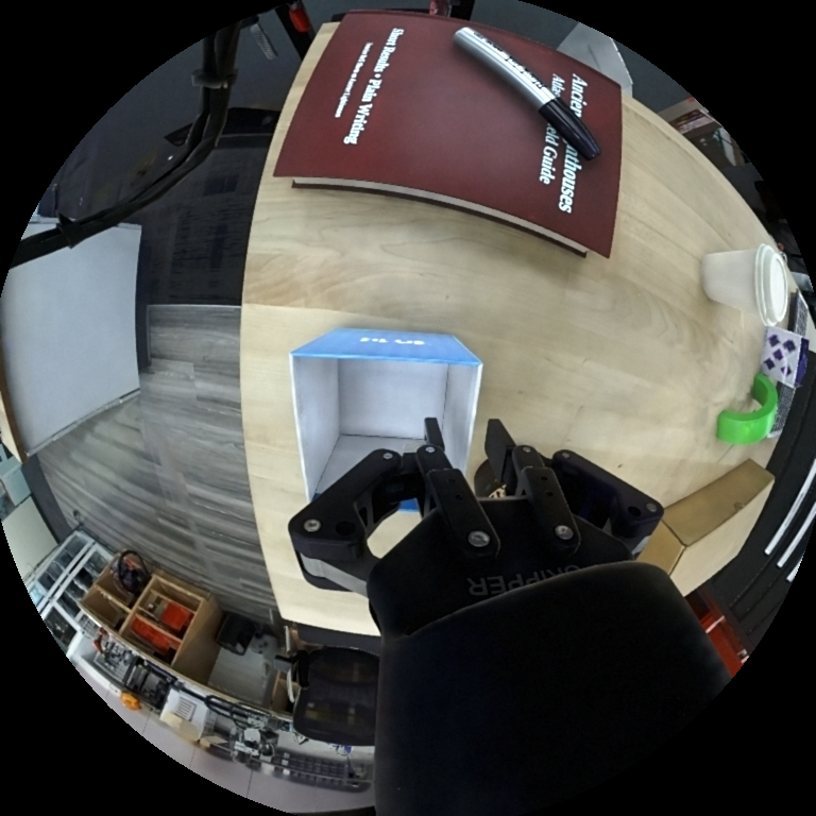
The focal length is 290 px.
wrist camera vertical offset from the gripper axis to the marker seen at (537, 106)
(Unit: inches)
up 8.9 inches
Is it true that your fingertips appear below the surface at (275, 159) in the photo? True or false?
true
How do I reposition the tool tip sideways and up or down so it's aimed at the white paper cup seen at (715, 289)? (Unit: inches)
right 11.7 inches / up 5.3 inches
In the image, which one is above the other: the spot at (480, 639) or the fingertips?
the fingertips
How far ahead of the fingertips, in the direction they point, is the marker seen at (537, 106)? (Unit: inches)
0.7 inches
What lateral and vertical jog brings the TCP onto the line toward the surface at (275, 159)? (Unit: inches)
left 5.5 inches / up 8.1 inches
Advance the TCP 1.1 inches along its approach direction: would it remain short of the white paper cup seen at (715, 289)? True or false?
true
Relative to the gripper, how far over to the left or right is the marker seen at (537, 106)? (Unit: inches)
right 2.2 inches
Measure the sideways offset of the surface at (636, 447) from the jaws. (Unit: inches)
right 8.9 inches
